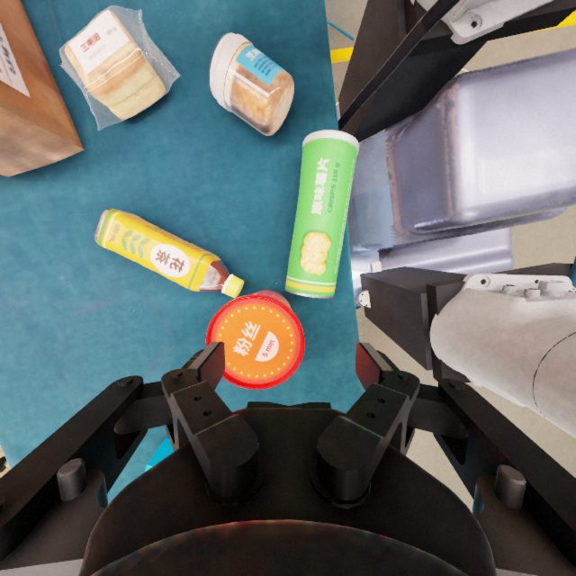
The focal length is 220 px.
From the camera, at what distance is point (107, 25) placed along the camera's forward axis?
26.3cm

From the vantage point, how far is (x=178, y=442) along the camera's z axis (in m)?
0.08

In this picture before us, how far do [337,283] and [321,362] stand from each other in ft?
0.46

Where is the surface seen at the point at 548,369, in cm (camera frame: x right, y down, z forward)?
(24.6, 7.7, 20.8)

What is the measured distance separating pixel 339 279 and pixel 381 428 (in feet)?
1.03

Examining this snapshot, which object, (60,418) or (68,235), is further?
(60,418)

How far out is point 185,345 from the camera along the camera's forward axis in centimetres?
38.8

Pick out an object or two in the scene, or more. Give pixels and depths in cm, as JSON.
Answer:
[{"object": "clear jar", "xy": [271, 86], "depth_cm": 25.8}, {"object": "wrapped sandwich pack", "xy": [126, 67], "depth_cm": 27.0}, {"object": "yellow tea bottle", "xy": [130, 243], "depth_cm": 30.5}, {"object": "green chips can", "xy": [322, 164], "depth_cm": 27.0}]

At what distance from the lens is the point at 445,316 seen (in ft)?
1.11

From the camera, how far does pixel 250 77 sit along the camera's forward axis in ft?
0.84

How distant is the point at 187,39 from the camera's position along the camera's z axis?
31.3 centimetres

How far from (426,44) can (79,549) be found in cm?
51.0

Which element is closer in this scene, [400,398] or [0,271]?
[400,398]

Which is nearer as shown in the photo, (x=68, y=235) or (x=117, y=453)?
(x=117, y=453)

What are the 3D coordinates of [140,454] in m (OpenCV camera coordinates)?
(-0.284, 0.323, 0.426)

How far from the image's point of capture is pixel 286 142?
333mm

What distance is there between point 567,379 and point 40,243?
69.4cm

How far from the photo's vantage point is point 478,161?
0.30 meters
